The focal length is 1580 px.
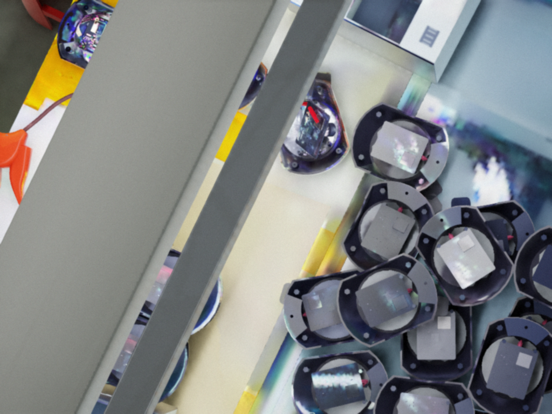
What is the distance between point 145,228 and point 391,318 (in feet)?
2.660

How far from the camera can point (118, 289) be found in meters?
0.851

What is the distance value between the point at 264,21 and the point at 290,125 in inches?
2.74

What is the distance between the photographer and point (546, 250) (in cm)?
161.4

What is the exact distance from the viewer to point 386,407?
165.1cm

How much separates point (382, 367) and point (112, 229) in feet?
2.785

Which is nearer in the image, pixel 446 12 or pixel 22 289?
pixel 22 289

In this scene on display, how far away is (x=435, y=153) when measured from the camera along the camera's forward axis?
1670 millimetres

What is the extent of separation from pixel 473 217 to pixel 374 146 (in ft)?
0.426

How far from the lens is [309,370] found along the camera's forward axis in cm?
169.4

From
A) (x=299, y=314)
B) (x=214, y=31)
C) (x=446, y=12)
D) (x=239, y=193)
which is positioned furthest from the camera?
(x=299, y=314)

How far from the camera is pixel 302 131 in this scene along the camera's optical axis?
1.708 meters

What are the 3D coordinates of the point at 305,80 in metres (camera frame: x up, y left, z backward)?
(0.064, -0.015, -0.801)

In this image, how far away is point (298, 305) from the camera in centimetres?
167.7

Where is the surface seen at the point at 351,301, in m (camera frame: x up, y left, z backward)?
(-0.100, -0.080, -1.664)

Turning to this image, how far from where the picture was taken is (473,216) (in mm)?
1649

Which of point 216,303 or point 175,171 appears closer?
point 175,171

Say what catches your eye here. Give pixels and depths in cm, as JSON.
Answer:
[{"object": "housing", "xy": [474, 281], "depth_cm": 162.1}]
